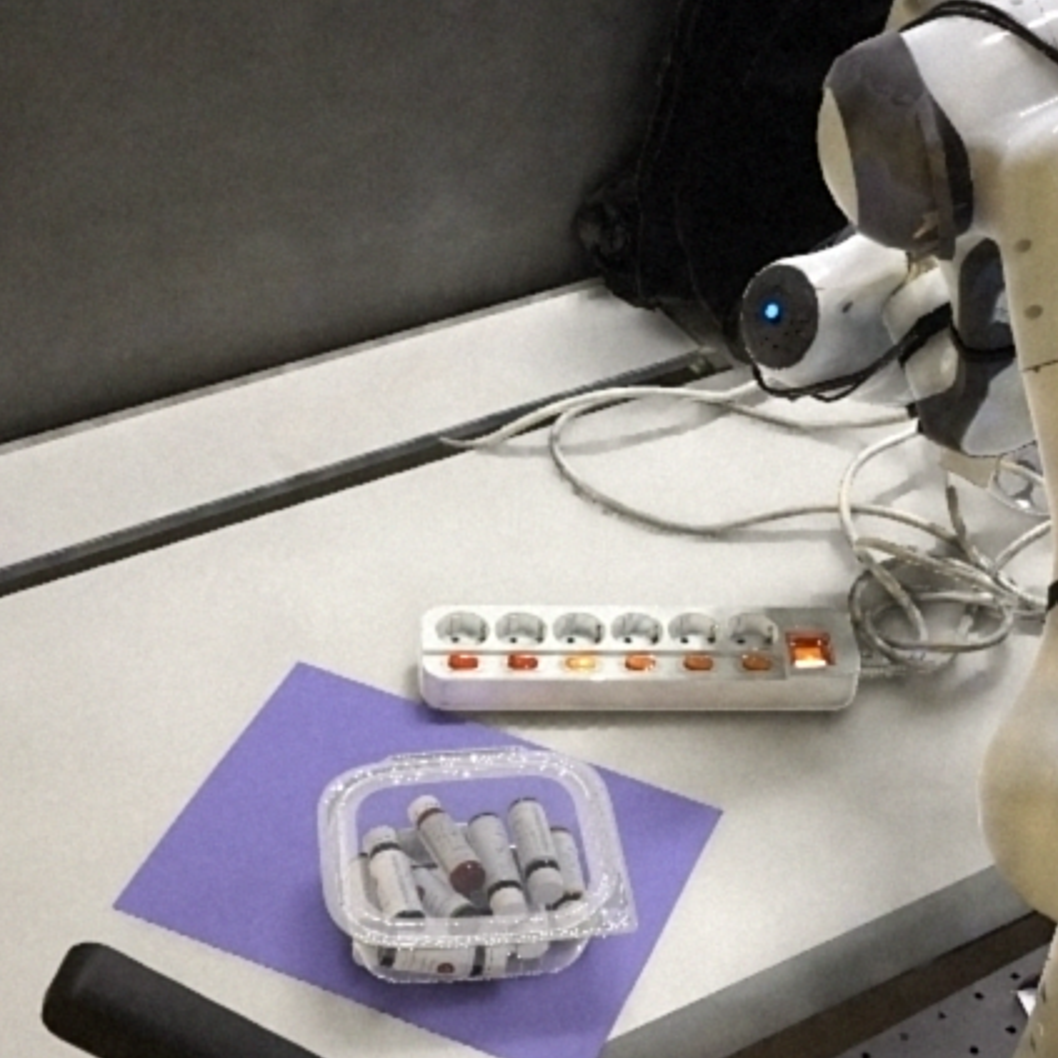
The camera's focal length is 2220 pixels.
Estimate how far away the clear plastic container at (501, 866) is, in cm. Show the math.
Actual size ≈ 19.0 cm
Opposite edges: (323, 877), (622, 850)
Size in the image = √((622 - 323)² + (877 - 850)²) = 300 px
Depth = focal length · actual size / size in the image = 2220 · 19.0 / 300 = 140.6 cm
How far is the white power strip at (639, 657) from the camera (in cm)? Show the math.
Actual size ≈ 34.3 cm
Opposite edges: (418, 657), (879, 657)
Size in the image = 879 - 418 = 461 px
Depth = focal length · actual size / size in the image = 2220 · 34.3 / 461 = 165.2 cm
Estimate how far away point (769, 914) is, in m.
1.461
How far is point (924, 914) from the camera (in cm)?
147.4
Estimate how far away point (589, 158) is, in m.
1.951
